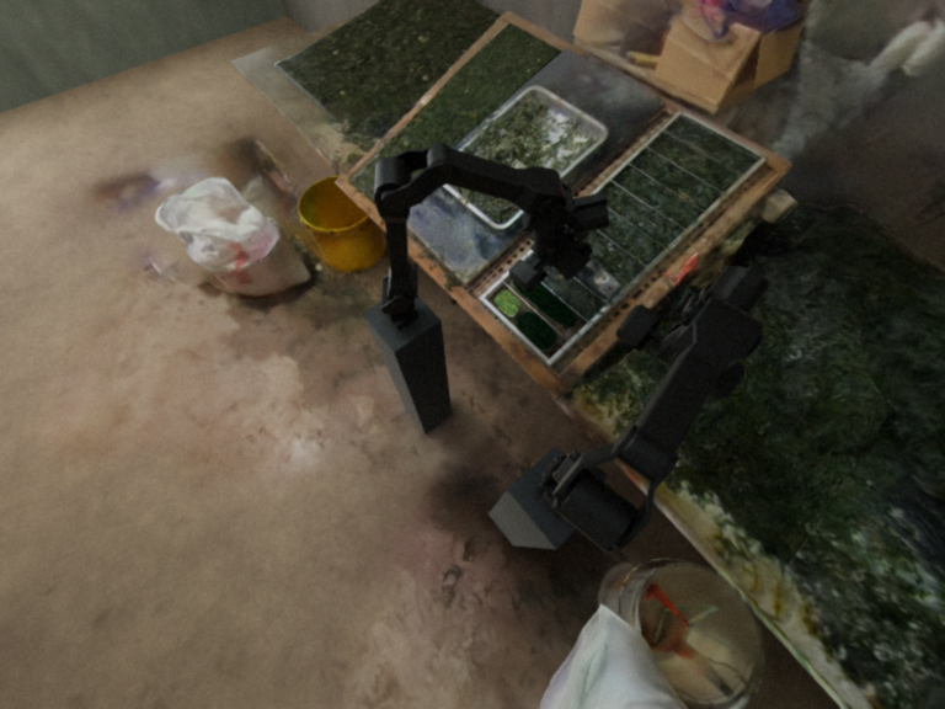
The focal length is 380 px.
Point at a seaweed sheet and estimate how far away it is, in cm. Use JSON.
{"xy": [697, 169], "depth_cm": 92.9}
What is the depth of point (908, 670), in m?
0.616
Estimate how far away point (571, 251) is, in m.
0.740
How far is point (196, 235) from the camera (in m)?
1.509
